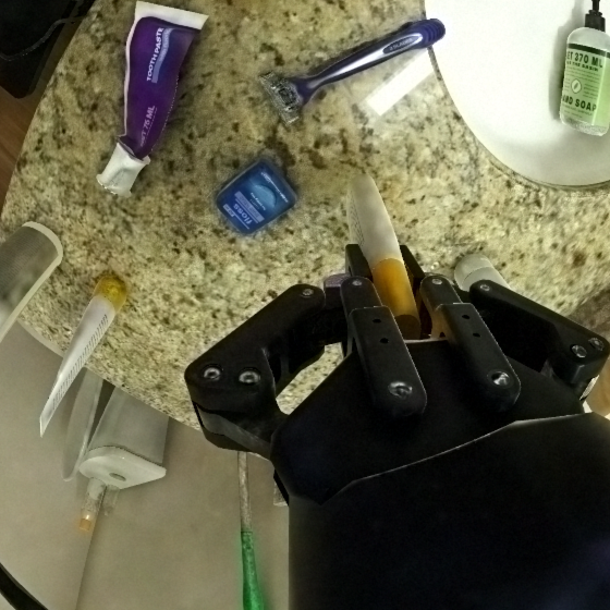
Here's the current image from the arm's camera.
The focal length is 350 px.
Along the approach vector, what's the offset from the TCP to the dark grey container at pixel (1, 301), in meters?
Estimated 0.017m.
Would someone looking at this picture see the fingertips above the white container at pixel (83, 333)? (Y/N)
Y.
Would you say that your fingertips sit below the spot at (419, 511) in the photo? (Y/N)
N.
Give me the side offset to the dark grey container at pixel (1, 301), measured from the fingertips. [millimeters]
Approximately 278mm left.
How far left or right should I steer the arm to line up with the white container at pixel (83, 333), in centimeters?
22.1cm left, more or less.
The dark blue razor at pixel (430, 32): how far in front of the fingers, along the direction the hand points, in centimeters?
About 7.0cm.
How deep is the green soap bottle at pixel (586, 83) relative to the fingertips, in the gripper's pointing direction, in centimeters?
17.2cm along the approach axis.
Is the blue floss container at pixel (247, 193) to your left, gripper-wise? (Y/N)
Y
